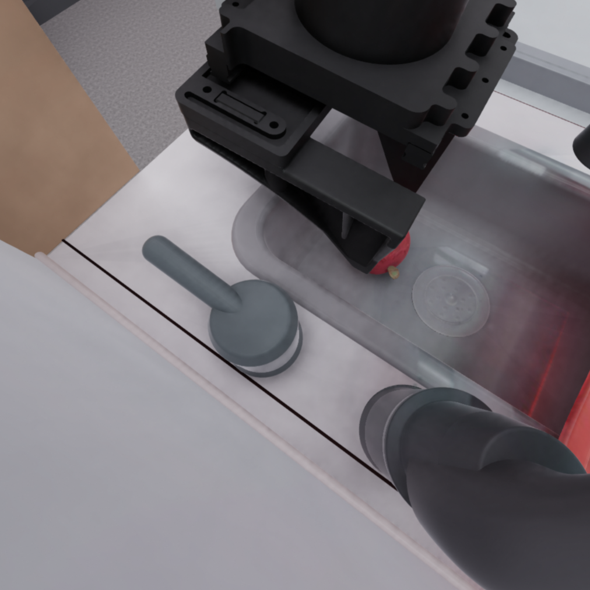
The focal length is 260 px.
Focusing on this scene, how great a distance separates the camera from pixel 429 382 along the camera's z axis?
0.130m

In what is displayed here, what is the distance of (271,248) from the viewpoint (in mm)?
192

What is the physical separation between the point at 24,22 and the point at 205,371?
16.5cm

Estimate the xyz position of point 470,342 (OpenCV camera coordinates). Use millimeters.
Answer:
(136, 38, 201)

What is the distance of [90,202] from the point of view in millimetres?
172

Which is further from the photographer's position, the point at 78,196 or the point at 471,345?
the point at 471,345

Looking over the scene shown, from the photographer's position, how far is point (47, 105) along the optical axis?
13.5 centimetres

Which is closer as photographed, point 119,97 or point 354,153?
point 354,153

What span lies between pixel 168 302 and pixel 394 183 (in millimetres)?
130

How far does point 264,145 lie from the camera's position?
9.9 cm

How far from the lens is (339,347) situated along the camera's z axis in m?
0.141

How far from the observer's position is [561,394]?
186mm

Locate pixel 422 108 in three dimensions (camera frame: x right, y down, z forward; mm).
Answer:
(39, -56, 84)

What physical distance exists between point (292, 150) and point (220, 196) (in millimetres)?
94

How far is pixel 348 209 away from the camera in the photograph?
0.329 ft

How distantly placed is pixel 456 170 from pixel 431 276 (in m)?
0.081

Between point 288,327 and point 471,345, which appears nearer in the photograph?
point 288,327
